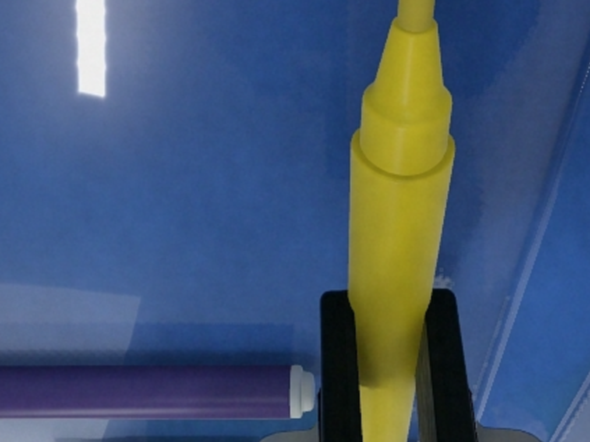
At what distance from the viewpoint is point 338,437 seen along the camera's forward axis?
0.099 m

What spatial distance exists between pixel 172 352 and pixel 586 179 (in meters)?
0.125

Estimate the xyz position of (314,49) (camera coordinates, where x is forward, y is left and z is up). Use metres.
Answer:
(0.113, -0.004, 0.031)

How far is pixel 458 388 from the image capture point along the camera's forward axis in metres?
0.102

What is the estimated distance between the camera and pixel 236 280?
0.163m

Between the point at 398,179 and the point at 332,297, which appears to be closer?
the point at 398,179

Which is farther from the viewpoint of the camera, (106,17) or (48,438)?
(48,438)

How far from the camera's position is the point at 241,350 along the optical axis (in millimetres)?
186

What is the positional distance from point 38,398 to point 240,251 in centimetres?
8.0

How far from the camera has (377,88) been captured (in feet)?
0.276

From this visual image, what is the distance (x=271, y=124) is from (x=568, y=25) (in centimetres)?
5.8

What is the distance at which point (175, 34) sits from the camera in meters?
0.113

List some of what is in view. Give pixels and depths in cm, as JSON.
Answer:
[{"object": "purple pen", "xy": [20, 384], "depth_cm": 18.7}, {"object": "yellow pen", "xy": [401, 208], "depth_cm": 9.0}]

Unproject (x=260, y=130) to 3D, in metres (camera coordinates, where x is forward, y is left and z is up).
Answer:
(0.127, 0.007, 0.018)

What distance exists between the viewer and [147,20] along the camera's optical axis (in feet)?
0.365

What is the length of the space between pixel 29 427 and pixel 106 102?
0.152m

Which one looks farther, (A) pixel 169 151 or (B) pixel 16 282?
(B) pixel 16 282

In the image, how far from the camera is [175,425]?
0.223 meters
